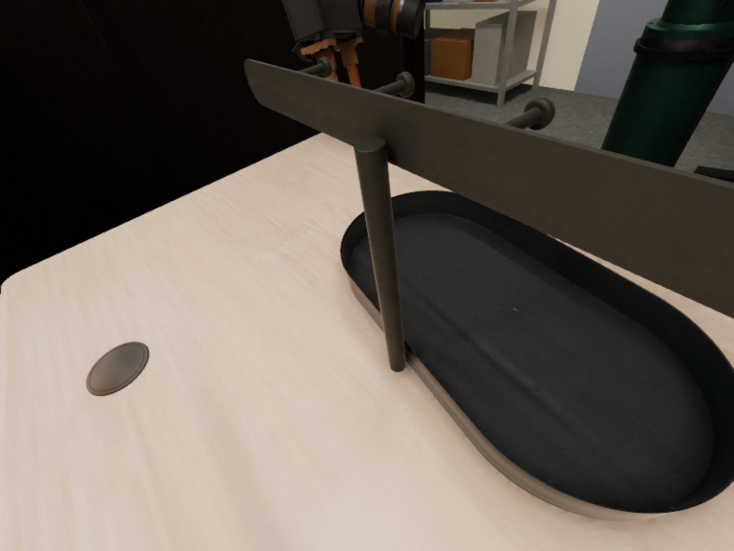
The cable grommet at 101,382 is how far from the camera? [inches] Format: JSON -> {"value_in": 10.4}
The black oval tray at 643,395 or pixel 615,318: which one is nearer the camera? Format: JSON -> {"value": "black oval tray at 643,395"}
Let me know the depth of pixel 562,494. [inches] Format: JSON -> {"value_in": 6.0}
